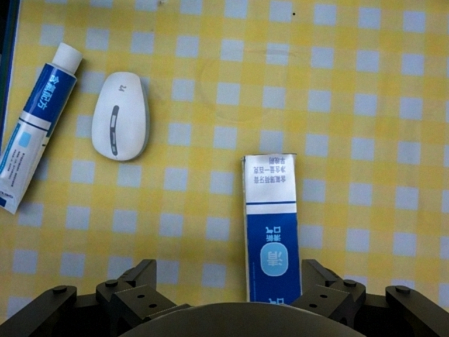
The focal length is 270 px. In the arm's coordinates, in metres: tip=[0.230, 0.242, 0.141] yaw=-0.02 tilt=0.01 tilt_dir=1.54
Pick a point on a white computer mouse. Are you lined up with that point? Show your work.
White computer mouse: pixel (114, 110)
Where the gripper would land: (226, 229)
Gap right in the image ~ -0.122 m
Gap up in the image ~ 0.134 m
Image right, in the arm's axes = (cos(yaw), sin(yaw)) = (cos(-0.02), sin(-0.02)) = (1.000, -0.020)
Image up, in the arm's axes = (-sin(yaw), cos(yaw)) = (0.020, 1.000)
Move = gap right * image right + gap up * image up = -0.122 * (1.000, -0.020) + 0.134 * (0.020, 1.000) = (-0.119, 0.136) m
Target = tip + move = (0.230, 0.242) + (-0.119, 0.136) = (0.111, 0.378) m
Distance to move = sqrt((-0.119)**2 + 0.136**2) = 0.181 m
Lined up (within 0.02 m)? 0.181 >= 0.02, so no
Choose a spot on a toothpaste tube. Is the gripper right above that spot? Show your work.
Toothpaste tube: pixel (23, 155)
Where the gripper would land: (226, 229)
Gap right in the image ~ -0.223 m
Gap up in the image ~ 0.085 m
Image right, in the arm's axes = (cos(yaw), sin(yaw)) = (cos(-0.02), sin(-0.02)) = (1.000, -0.020)
Image up, in the arm's axes = (-sin(yaw), cos(yaw)) = (0.020, 1.000)
Move = gap right * image right + gap up * image up = -0.223 * (1.000, -0.020) + 0.085 * (0.020, 1.000) = (-0.221, 0.089) m
Target = tip + move = (0.230, 0.242) + (-0.221, 0.089) = (0.009, 0.331) m
Distance to move = sqrt((-0.221)**2 + 0.089**2) = 0.238 m
Lined up (within 0.02 m)? 0.238 >= 0.02, so no
